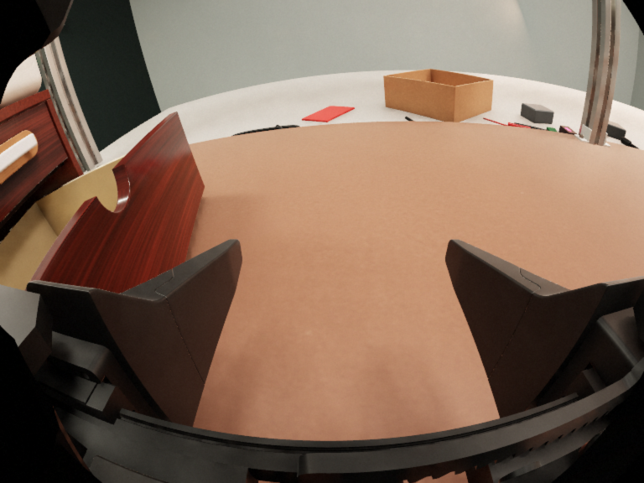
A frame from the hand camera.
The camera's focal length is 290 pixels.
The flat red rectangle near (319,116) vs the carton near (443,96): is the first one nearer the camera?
no
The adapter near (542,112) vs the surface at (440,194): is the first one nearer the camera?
no
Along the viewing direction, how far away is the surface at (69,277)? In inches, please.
~3.3 in
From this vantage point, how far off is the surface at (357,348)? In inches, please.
~6.1 in
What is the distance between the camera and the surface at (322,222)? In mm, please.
~250 mm
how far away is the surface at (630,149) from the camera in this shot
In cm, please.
~31.0 cm
